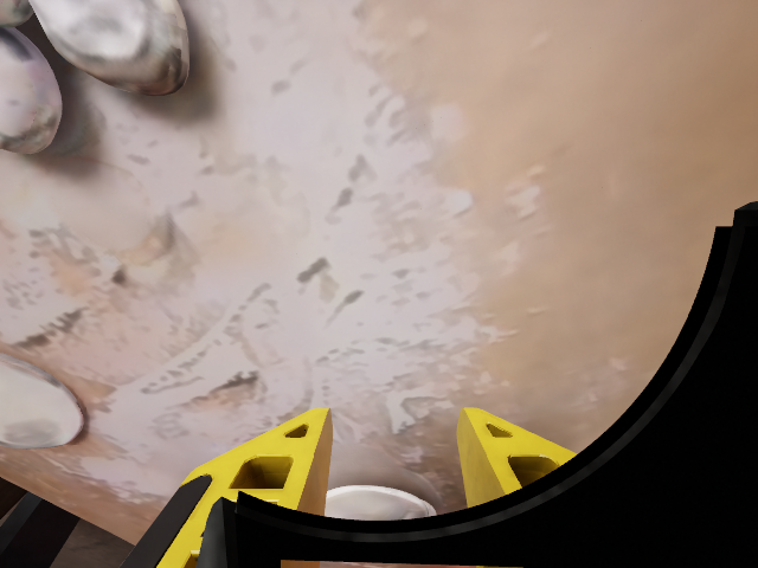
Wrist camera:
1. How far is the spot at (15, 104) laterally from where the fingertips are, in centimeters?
Just about 9.2 centimeters to the left.
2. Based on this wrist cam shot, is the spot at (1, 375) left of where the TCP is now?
Yes
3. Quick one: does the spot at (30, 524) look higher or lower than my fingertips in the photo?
In the photo, the spot at (30, 524) appears lower than the fingertips.
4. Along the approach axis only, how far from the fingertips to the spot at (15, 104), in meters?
Around 0.031 meters to go.
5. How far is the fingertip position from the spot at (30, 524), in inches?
My estimate: 16.8 inches.
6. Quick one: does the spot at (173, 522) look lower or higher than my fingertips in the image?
In the image, the spot at (173, 522) appears lower than the fingertips.
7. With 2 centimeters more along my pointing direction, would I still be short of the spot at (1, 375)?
Yes
